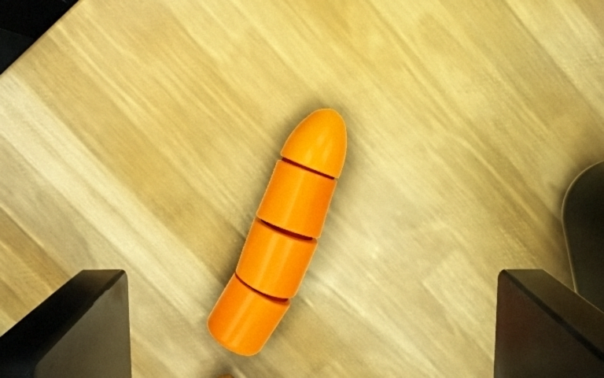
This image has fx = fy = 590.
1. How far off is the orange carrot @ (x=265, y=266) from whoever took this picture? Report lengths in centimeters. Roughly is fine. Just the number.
29
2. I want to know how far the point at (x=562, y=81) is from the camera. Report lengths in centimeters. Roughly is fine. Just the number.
32
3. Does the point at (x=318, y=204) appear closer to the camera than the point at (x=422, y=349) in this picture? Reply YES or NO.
YES.
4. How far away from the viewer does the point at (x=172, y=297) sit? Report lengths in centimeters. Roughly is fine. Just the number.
33
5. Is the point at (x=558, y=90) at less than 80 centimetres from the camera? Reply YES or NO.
YES.
